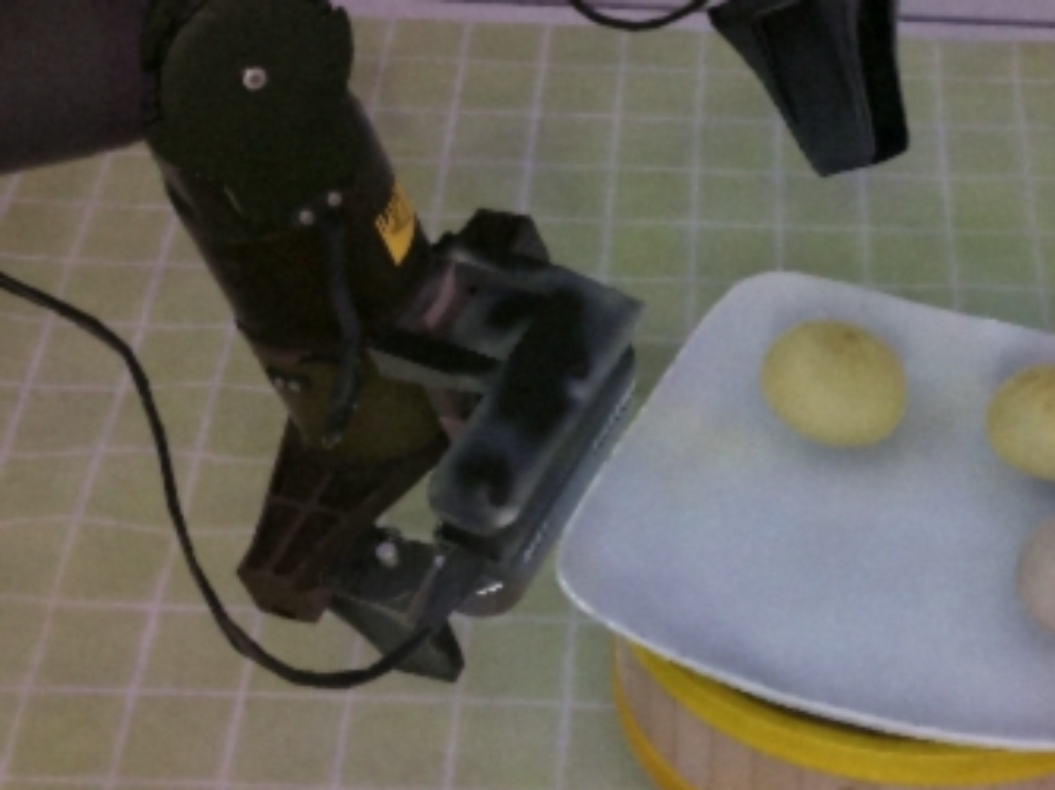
<question>Range to the yellow steamed bun seen at [813, 396]? Tell me briefly.</question>
<answer>Maybe 1075 mm.</answer>
<question>the yellow steamed bun seen at [813, 396] broader than 30 mm
Answer yes or no.</question>
<answer>yes</answer>
